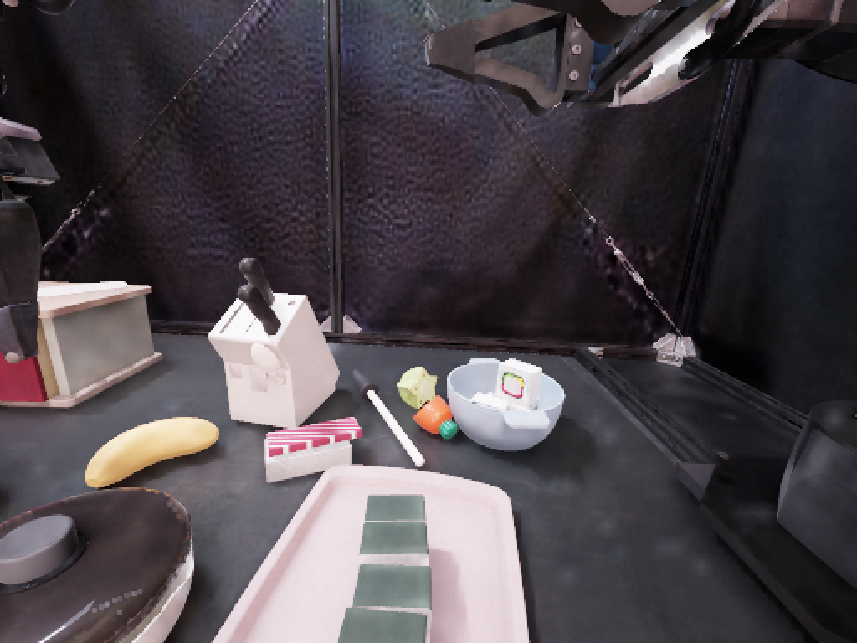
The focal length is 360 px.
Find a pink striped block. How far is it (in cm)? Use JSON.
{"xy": [330, 449], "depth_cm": 30.8}
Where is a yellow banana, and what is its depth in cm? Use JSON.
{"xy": [121, 454], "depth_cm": 27.8}
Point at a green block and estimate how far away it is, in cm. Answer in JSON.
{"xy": [379, 506], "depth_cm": 22.1}
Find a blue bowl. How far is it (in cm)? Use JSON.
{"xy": [524, 434], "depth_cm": 32.7}
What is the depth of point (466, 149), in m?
0.57
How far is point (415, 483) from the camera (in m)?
0.29
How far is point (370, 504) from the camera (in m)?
0.22
